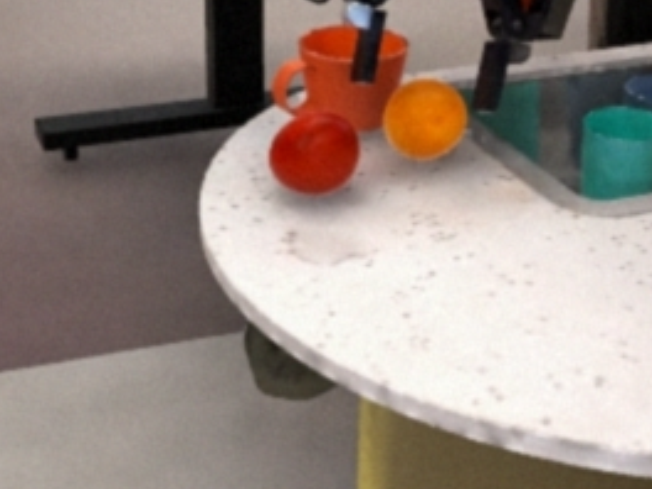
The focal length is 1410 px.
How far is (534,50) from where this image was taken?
2563mm

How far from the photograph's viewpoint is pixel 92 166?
6.783ft

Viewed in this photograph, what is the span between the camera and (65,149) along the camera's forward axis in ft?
6.776

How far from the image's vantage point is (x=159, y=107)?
2.111 metres

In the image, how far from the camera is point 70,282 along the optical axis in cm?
175.5

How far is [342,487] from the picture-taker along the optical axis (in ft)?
4.574

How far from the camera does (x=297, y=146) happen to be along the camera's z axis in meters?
0.643

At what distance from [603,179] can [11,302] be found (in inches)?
43.12

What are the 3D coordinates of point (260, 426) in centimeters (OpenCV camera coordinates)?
(-6.8, 18.7, 148.6)

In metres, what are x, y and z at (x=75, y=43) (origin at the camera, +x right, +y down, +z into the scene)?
(-0.454, -0.365, 2.555)

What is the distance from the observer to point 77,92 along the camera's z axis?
2.334 meters

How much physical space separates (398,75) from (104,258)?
113.2cm
